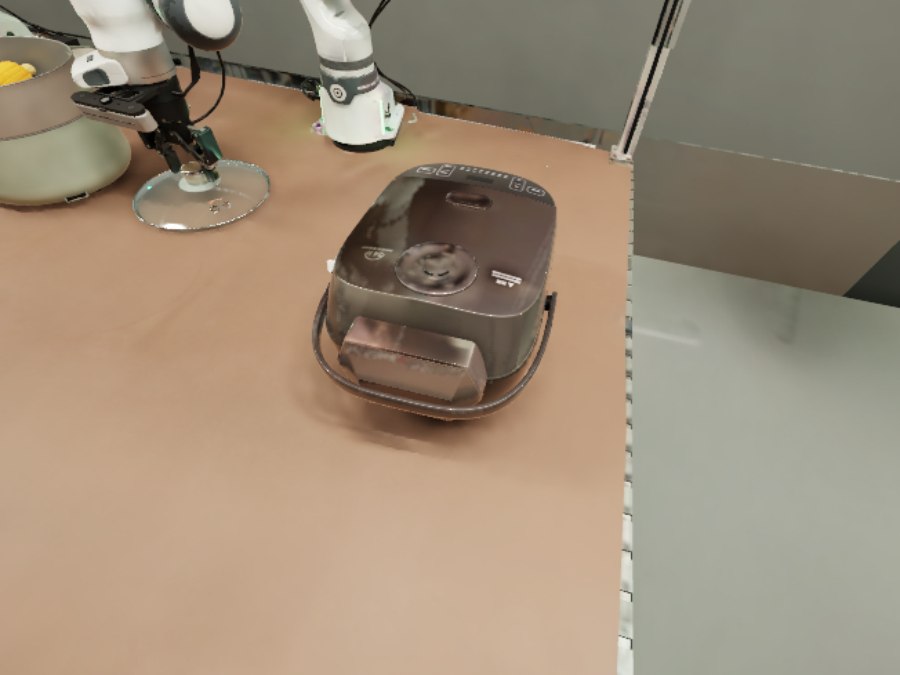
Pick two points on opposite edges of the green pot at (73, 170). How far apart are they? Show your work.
Actual size ≈ 12.7 cm
Opposite edges: (39, 132), (54, 202)
Size in the image = √((54 − 39)² + (202 − 132)²) = 72 px
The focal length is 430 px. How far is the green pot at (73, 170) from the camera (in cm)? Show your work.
Distance = focal length × actual size ÷ size in the image = 430 × 12.7 ÷ 72 = 75.8 cm
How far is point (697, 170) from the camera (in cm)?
164.0
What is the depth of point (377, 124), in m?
0.975
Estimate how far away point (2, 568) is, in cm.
42.9
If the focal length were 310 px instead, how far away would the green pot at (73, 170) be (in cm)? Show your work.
Distance = focal length × actual size ÷ size in the image = 310 × 12.7 ÷ 72 = 54.7 cm
